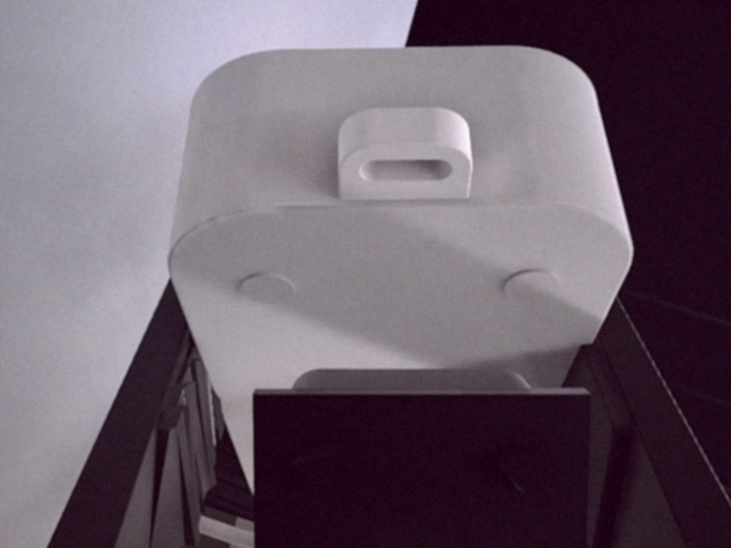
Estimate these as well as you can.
**Question:** How far off is the surface at <464, 430> from the surface at <688, 319>? Roughly is fine.
**Answer:** 1.96 m

**Question:** Between the surface at <633, 157> and the surface at <263, 445>, what's the distance? Roughly is fine.
**Answer:** 1.83 m

**Question:** The surface at <633, 157>: less than 4 m from camera? Yes or no?
**Answer:** yes

**Question:** From the camera, how far is the surface at <263, 445>? Roughly is fine.
**Answer:** 0.07 m

